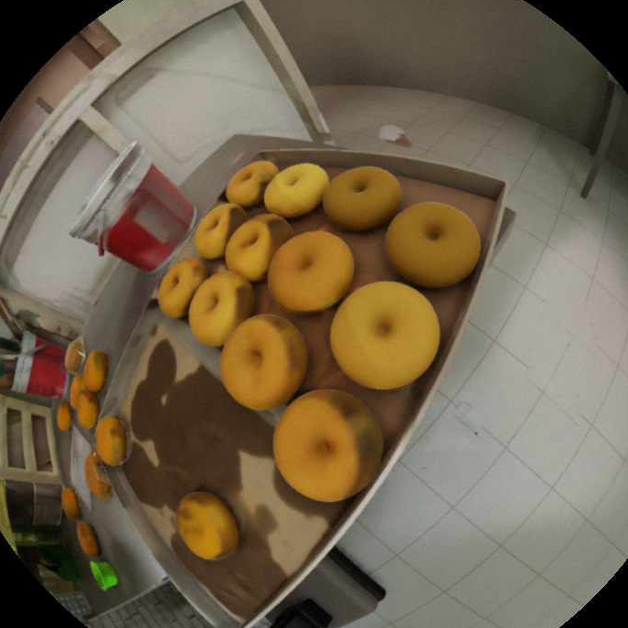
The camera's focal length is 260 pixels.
Please compute the straight-line distance between the round yellow food seen at (106, 443) and the yellow donut seen at (198, 516). Measure in metres. Tell me briefly.
Around 0.226m.
The yellow donut seen at (198, 516) is how far from the camera? Measure in metres. Tell me briefly.
0.188m or so.
So how far away from us is the spot at (278, 326) in this picture? Measure in metres. Tell me briefly.
I'd say 0.230m.
Camera-to-round yellow food seen at (106, 443) range? Measure in metres. Use a full sentence.
The camera is 0.281m from the round yellow food seen at (106, 443).
I'd like to know the distance between the red bucket seen at (133, 218) and the spot at (496, 553). Measure in metres. Tell me briefly.
Roughly 1.400m.
Is the red bucket seen at (133, 218) more distant from the camera than 0.2m? (Y/N)
Y
